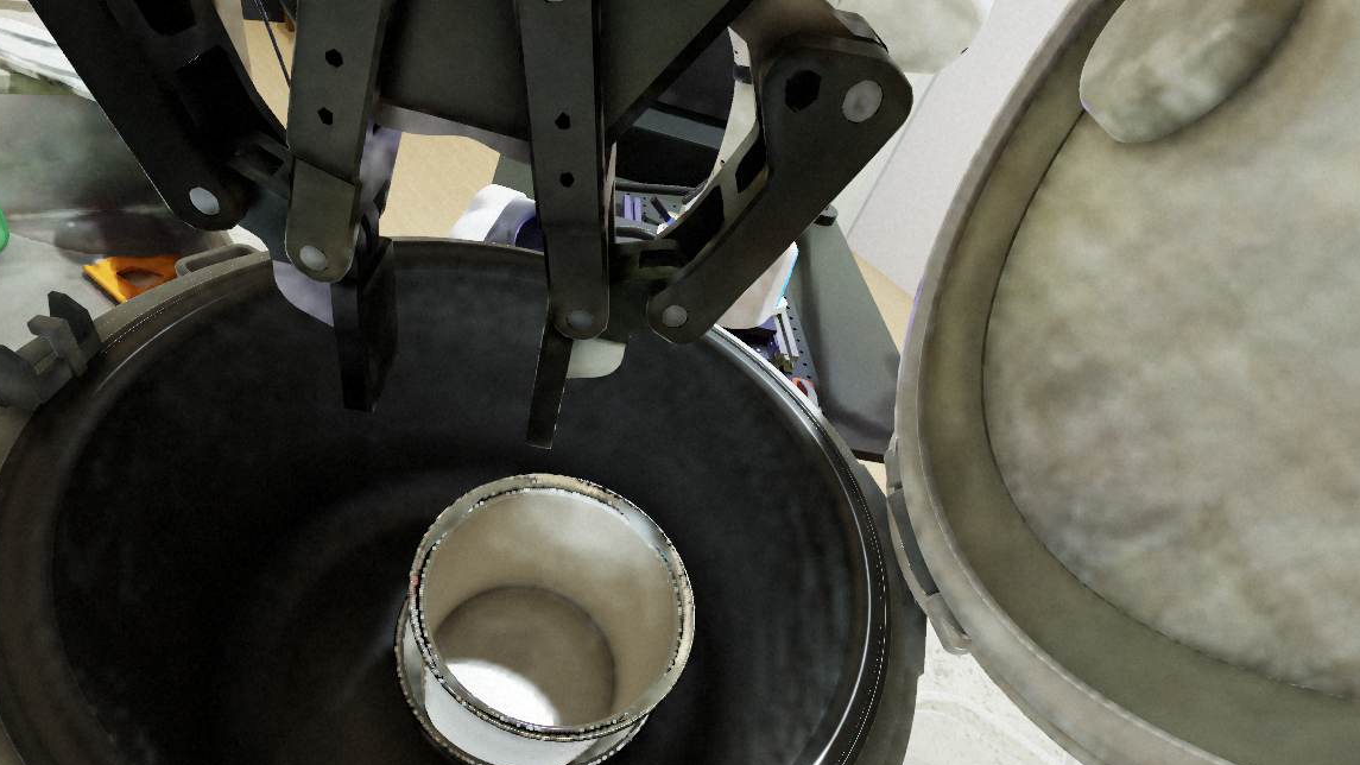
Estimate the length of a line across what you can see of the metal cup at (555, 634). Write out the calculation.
Physical size ≈ 10.9 cm
Edge pixels: (528, 473), (577, 756)
Size in the image = √((577 - 528)² + (756 - 473)²) = 287 px
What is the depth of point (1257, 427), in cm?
13.0
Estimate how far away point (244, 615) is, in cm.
26.6
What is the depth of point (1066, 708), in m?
0.14
